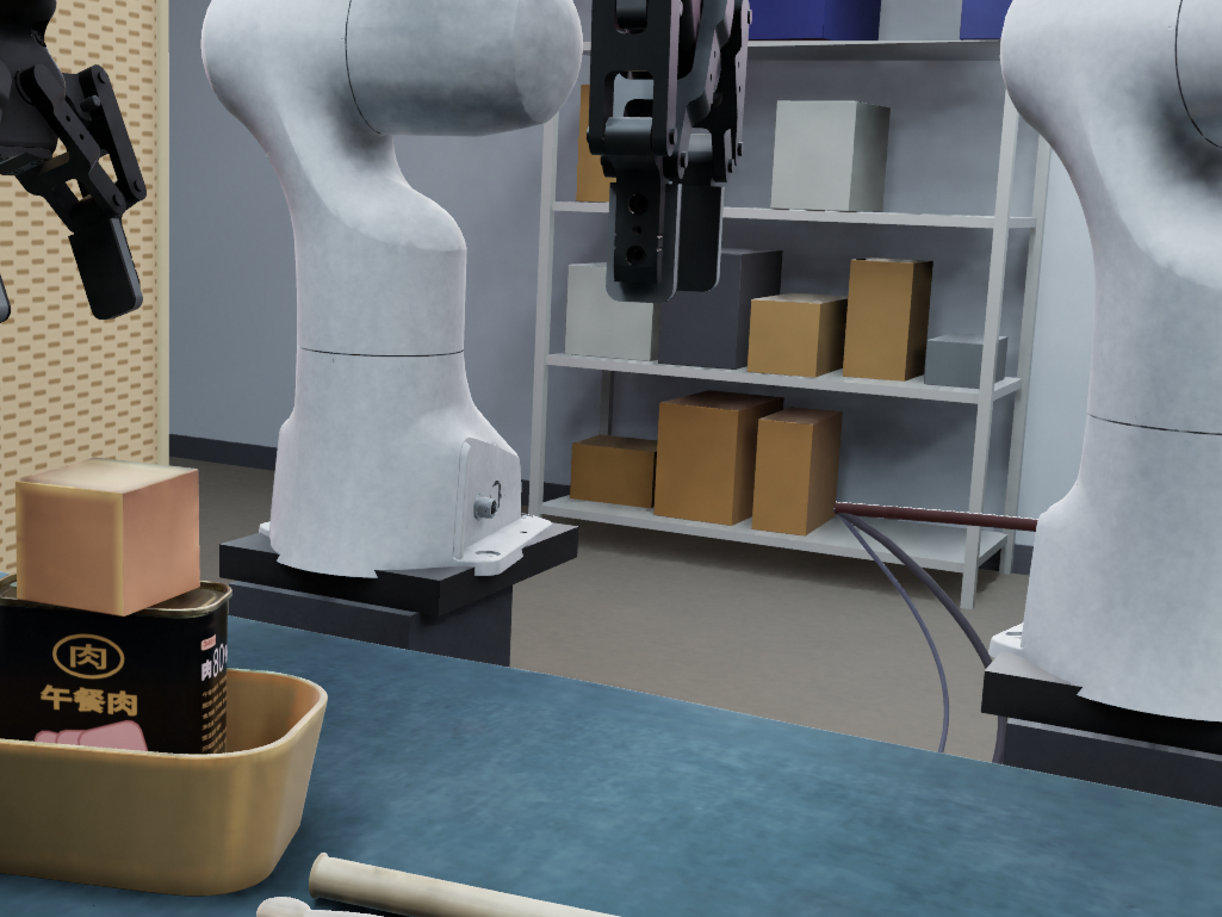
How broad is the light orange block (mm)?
71 mm
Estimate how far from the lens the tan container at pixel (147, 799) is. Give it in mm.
598 mm
